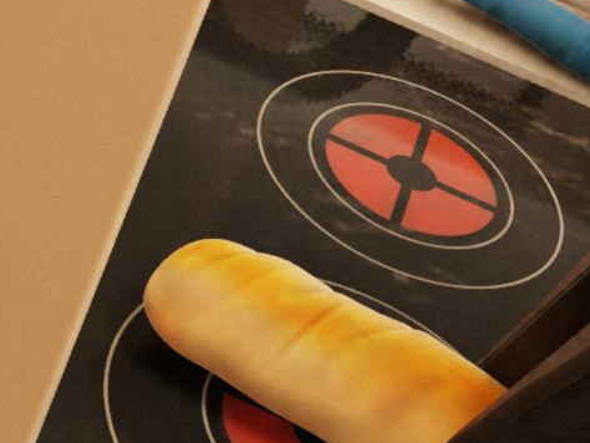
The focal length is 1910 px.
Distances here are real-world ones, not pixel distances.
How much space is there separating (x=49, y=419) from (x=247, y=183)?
11.3 centimetres

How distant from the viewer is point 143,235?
47.4cm

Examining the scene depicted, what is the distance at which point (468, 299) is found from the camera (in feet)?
1.647

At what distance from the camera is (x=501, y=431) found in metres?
0.403

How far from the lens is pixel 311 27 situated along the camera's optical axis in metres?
0.577

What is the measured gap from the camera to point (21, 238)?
0.994 feet

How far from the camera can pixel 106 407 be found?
425 mm

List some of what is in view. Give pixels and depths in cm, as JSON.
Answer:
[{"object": "breadstick", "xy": [197, 304], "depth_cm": 42.1}, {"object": "blue handled fork", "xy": [578, 46], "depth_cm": 61.0}]

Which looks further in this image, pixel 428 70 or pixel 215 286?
pixel 428 70

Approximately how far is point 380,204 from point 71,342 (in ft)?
0.697

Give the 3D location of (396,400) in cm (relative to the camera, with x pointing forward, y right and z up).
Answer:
(41.5, 2.2, -3.8)

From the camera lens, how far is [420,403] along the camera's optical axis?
0.415 meters

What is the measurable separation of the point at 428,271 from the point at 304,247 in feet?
0.115

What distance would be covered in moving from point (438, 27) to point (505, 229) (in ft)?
0.338

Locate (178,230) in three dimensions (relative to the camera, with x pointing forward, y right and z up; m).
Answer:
(0.481, -0.029, -0.002)

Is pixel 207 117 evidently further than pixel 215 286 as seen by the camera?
Yes

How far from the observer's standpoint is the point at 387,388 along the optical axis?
415 millimetres
